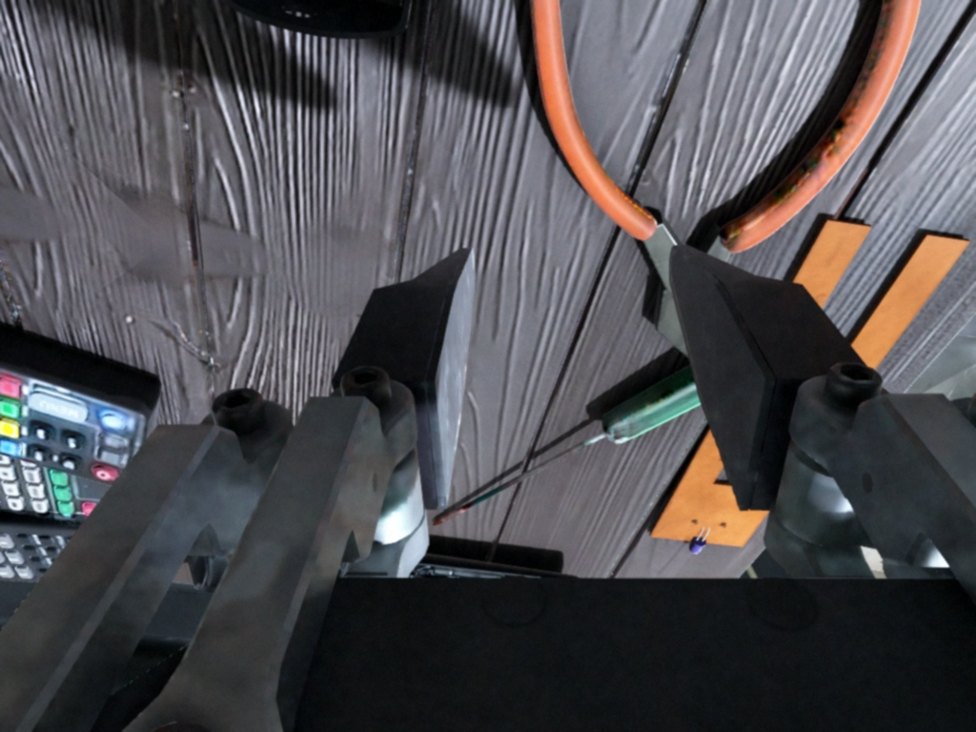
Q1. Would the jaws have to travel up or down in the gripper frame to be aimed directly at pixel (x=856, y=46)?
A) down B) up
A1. B

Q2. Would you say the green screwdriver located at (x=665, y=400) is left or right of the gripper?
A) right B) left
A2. A

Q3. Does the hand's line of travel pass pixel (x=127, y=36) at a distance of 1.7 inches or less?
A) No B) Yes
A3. A

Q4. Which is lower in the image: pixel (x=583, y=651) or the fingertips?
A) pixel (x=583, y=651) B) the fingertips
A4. A

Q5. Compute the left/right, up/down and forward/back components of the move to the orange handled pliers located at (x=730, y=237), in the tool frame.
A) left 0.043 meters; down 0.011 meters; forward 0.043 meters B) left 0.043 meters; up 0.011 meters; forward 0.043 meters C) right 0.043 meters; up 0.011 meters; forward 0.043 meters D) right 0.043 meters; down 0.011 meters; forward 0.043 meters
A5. D

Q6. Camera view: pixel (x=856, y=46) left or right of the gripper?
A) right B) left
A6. A

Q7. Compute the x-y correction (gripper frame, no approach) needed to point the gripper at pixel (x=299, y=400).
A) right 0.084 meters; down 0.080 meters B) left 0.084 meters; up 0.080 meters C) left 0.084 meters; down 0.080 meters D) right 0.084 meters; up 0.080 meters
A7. C

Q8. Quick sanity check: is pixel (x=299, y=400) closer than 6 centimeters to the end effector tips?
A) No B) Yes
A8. A

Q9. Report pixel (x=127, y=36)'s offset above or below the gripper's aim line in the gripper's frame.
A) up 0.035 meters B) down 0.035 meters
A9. A

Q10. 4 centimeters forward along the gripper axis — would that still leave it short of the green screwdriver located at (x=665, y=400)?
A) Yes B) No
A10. A

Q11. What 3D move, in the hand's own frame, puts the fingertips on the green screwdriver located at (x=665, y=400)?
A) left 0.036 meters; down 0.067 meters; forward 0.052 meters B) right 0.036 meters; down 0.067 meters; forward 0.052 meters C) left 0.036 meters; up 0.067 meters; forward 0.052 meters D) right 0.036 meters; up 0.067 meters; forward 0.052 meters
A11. B

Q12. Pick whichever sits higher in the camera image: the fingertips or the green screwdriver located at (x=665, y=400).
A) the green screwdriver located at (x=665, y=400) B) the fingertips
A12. B

